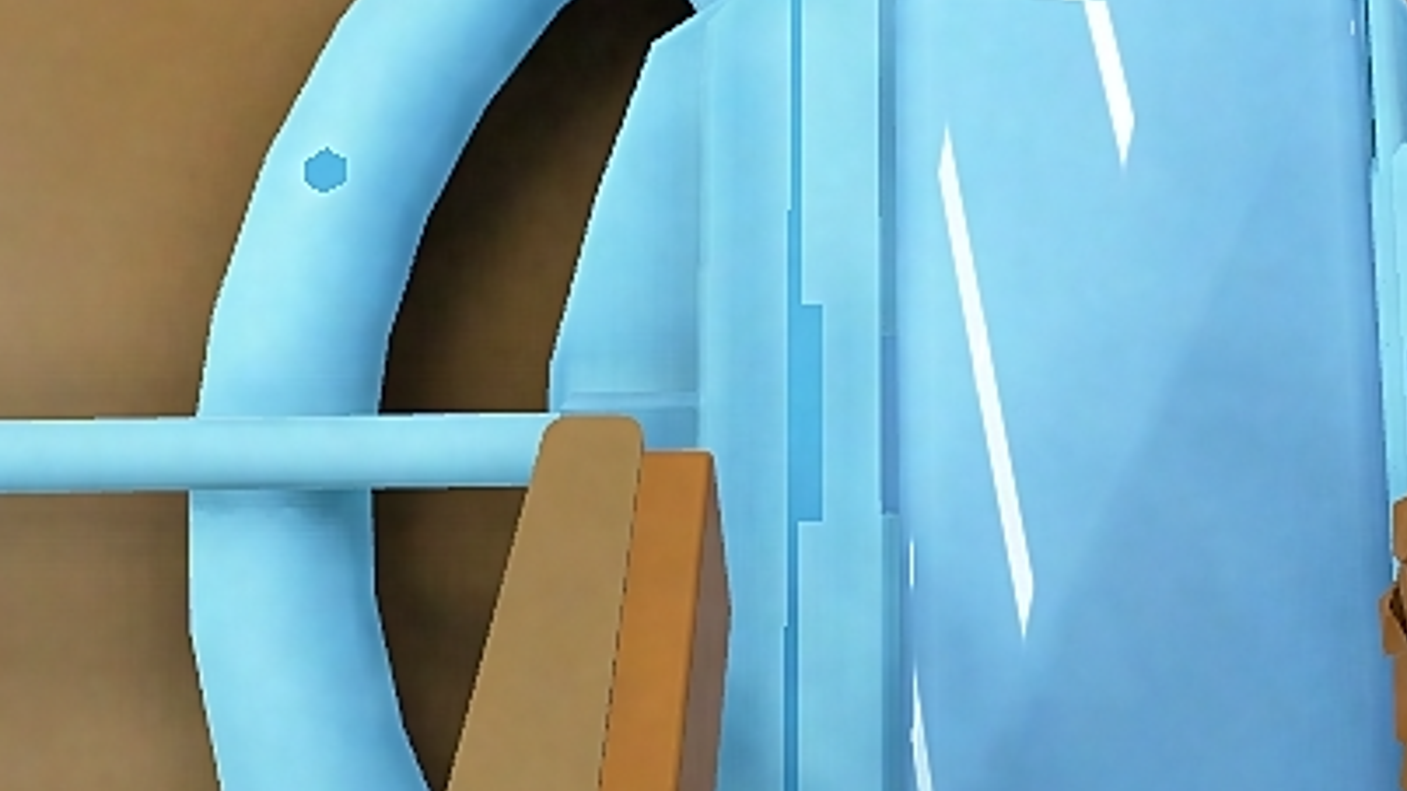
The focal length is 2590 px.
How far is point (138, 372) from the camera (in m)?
0.161
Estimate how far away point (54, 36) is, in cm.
16.7
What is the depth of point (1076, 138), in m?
0.135
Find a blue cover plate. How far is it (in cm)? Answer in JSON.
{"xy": [1149, 680], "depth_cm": 12.7}
